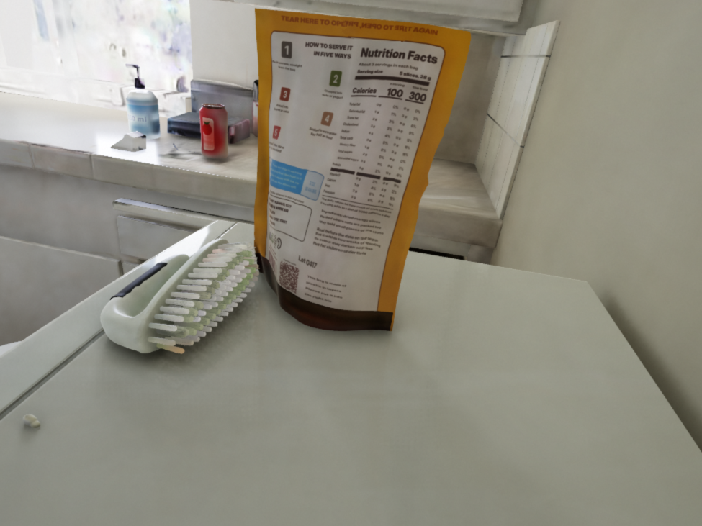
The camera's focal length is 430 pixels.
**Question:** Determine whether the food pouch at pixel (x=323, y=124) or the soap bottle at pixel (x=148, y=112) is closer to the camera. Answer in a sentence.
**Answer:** Comparing how far the food pouch at pixel (x=323, y=124) and the soap bottle at pixel (x=148, y=112) are from the camera, the nearer is the food pouch.

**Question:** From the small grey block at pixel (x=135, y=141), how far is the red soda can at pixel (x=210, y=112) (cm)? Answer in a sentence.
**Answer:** In the real scene, the small grey block at pixel (x=135, y=141) and the red soda can at pixel (x=210, y=112) are separated by 19.2 cm, point to point.

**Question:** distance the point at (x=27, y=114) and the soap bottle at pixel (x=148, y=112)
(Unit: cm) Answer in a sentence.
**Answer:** The vector from the point at (x=27, y=114) to the soap bottle at pixel (x=148, y=112) has a length of 44.2 cm.

